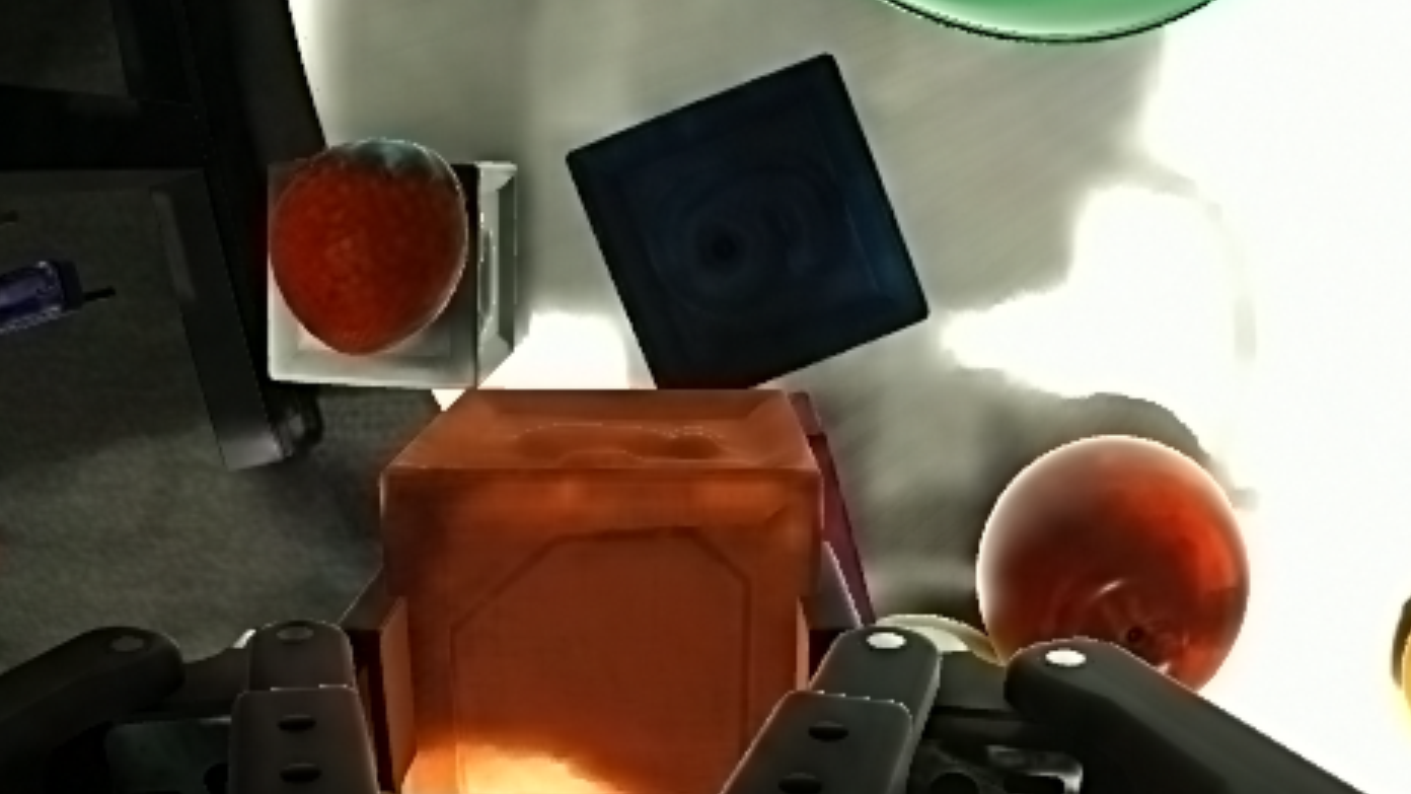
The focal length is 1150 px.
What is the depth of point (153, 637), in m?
0.112
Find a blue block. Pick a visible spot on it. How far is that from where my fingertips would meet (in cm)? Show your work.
Where the fingertips would meet: at (615, 603), depth: about 16.5 cm
Blue block: at (731, 226), depth: about 21.7 cm
Forward = object depth - fingertip depth = 21.7 - 16.5 = 5.2 cm
Right of the fingertips: about 1.9 cm
Down from the fingertips: about -5.8 cm
Straight-line distance = sqrt(forward^2 + right^2 + down^2) = sqrt(5.2^2 + 1.9^2 + (-5.8)^2) = 8.0 cm
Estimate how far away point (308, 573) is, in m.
1.111
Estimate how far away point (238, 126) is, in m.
1.059
